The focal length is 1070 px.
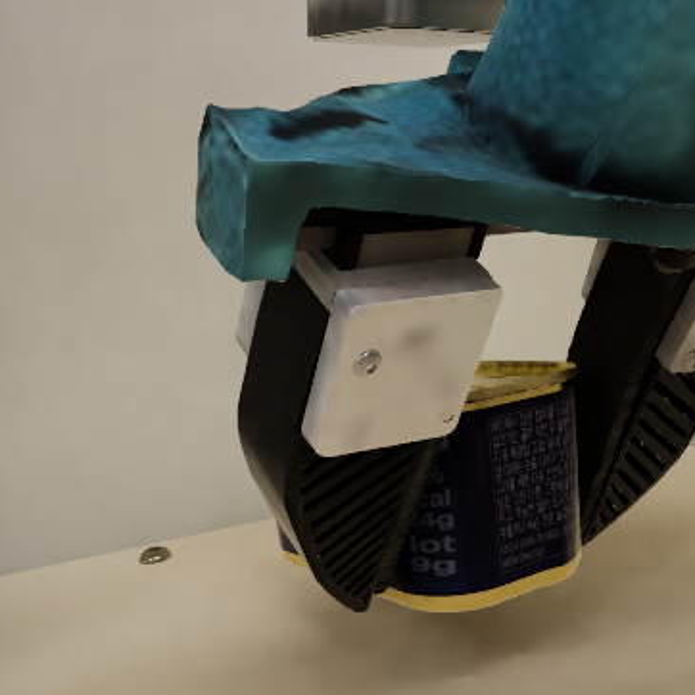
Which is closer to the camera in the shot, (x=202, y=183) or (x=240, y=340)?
(x=202, y=183)

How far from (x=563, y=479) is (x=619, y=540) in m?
0.101

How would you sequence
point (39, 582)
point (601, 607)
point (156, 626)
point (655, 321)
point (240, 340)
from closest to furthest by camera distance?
1. point (240, 340)
2. point (655, 321)
3. point (601, 607)
4. point (156, 626)
5. point (39, 582)

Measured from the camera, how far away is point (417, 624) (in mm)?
299

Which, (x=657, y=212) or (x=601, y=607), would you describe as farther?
(x=601, y=607)

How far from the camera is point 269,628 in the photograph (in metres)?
0.313

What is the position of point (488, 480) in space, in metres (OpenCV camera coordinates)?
(0.032, 0.030, 0.241)

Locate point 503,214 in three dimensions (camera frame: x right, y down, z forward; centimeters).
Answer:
(2.6, -2.2, 17.9)

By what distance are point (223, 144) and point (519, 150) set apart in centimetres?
5.4

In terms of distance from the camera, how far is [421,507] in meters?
0.242

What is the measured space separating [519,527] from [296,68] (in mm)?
232

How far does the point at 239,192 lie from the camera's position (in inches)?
6.60

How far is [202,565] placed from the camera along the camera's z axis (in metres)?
0.382

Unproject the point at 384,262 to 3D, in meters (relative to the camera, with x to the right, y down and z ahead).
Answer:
(0.007, -0.015, 0.191)

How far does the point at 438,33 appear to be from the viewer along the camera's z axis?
24.5 centimetres

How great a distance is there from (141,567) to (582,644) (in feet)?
0.593

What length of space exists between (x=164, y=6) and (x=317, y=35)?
16.5cm

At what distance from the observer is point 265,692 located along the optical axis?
0.889 feet

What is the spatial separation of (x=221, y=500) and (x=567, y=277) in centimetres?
17.0

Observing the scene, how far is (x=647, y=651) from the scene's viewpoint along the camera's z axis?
26.1 centimetres

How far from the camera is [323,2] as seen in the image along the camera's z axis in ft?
0.830

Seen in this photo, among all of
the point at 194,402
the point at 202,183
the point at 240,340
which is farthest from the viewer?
the point at 194,402

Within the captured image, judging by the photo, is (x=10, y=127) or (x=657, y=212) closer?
(x=657, y=212)
